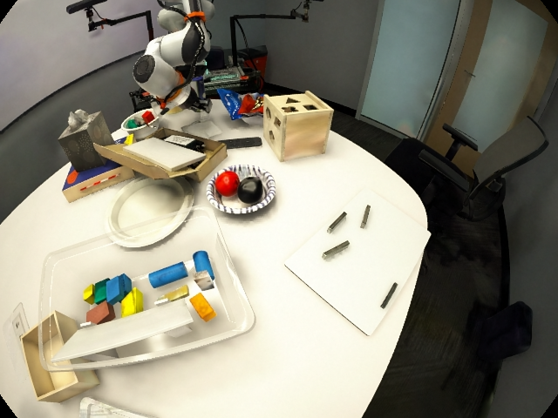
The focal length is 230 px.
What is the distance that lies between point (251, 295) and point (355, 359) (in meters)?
0.206

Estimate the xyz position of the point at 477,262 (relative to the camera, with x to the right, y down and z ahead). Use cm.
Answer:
(149.9, 40.5, 125.8)

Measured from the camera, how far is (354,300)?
1.200 feet

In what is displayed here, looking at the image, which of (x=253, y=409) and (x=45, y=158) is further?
(x=45, y=158)

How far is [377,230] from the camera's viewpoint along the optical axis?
1.533 ft

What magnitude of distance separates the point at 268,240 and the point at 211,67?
1126 millimetres

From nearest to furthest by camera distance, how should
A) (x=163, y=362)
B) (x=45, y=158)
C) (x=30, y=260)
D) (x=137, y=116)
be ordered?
(x=163, y=362), (x=30, y=260), (x=137, y=116), (x=45, y=158)

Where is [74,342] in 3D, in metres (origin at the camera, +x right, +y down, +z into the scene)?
(-0.292, 0.191, 0.196)

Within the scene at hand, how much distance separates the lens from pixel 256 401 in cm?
25.8

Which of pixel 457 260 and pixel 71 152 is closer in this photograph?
pixel 71 152

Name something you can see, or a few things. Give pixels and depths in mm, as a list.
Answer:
- open cardboard box (219, 150): 564 mm
- white board (384, 245): 443 mm
- wooden toy box (293, 136): 555 mm
- chair (432, 177): 974 mm
- grey tissue box (98, 129): 476 mm

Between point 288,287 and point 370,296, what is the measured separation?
0.151m

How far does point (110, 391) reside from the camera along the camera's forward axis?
0.225m

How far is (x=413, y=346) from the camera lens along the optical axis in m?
0.935

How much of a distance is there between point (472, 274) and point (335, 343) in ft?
5.177

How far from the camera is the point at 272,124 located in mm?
582

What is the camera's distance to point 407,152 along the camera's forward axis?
3.559 feet

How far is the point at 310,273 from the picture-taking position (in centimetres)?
40.0
